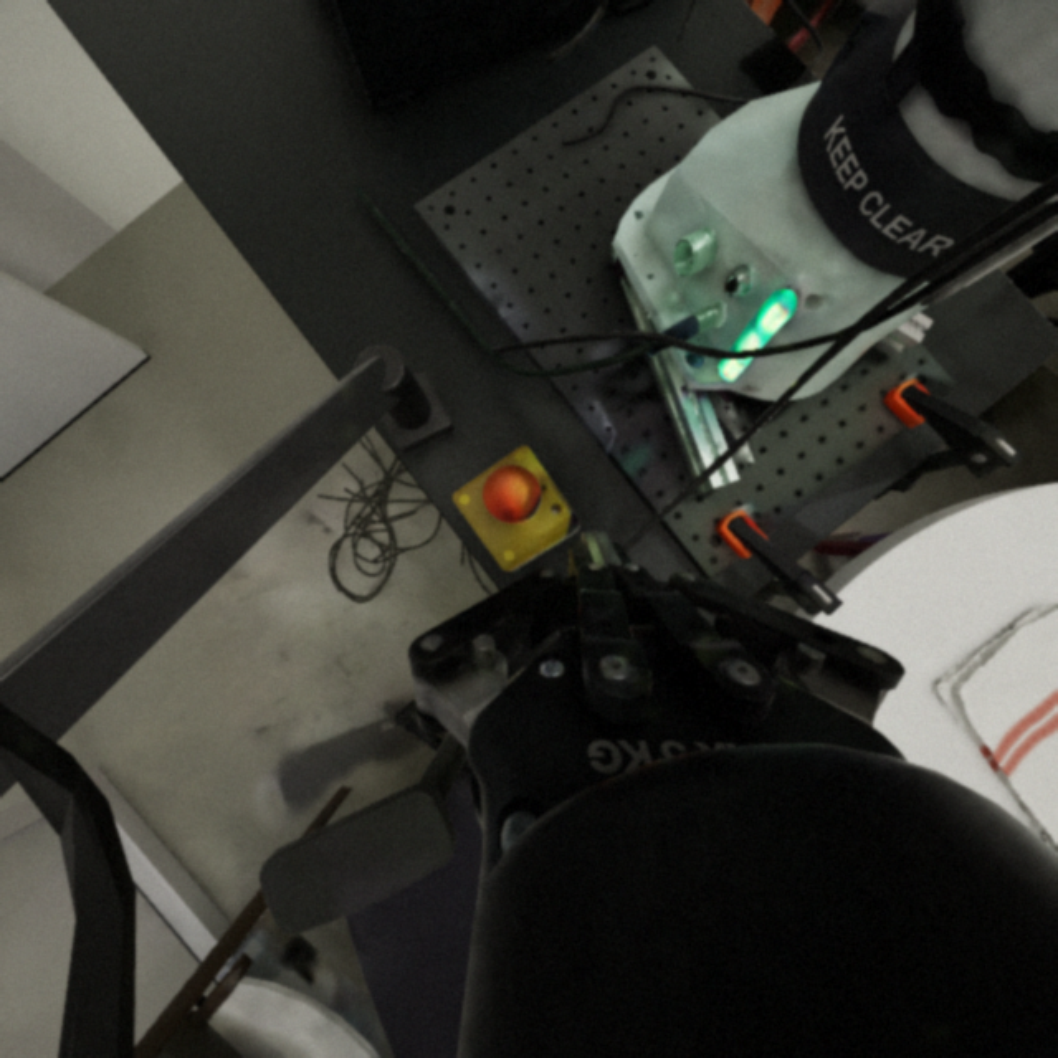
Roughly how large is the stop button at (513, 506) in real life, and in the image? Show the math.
Real size ≈ 7.9 cm
Edge pixels: (487, 469), (545, 551)
Size in pixels = √((545 - 487)² + (551 - 469)²) = 100 px
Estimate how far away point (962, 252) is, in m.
0.131
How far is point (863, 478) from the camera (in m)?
0.317
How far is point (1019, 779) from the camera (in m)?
0.297
